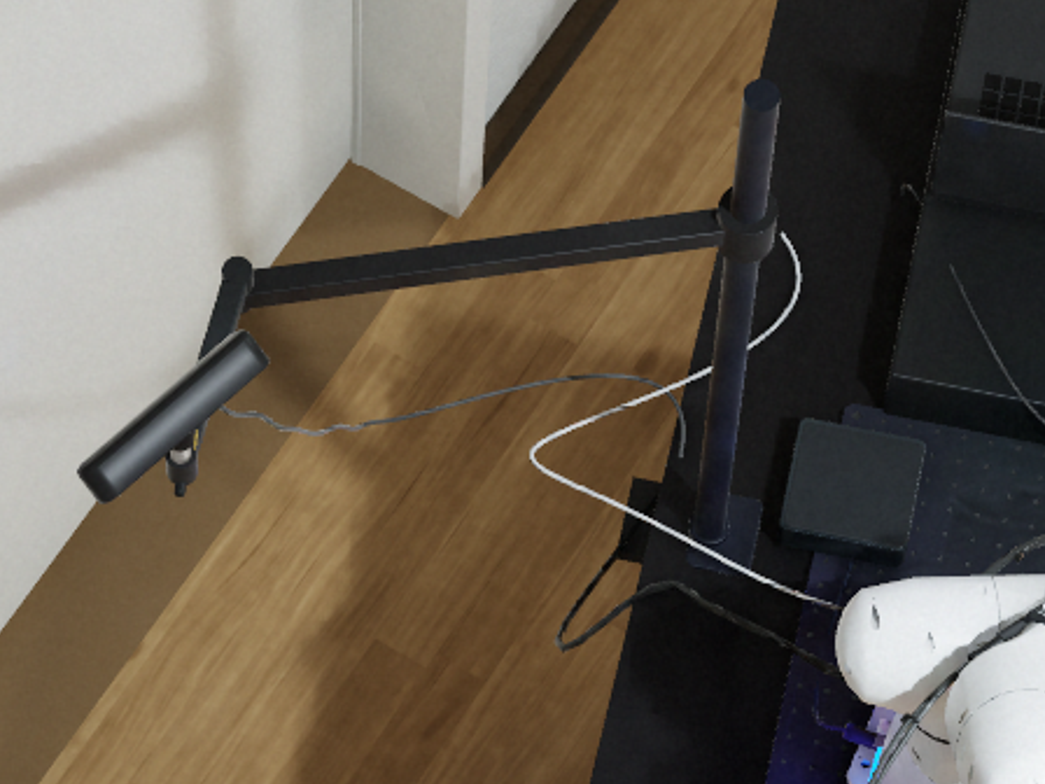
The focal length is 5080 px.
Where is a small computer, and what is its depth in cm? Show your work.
Position in the image: (829, 463)
Opposite edges: (838, 557), (864, 429)
Size in pixels = √((864 − 838)² + (557 − 429)²) = 131 px
Real size ≈ 12.1 cm
Depth = focal length × real size / size in pixels = 5080 × 12.1 / 131 = 469.2 cm
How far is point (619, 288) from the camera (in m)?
5.60
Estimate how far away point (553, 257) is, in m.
4.08
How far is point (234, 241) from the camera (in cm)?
541.7
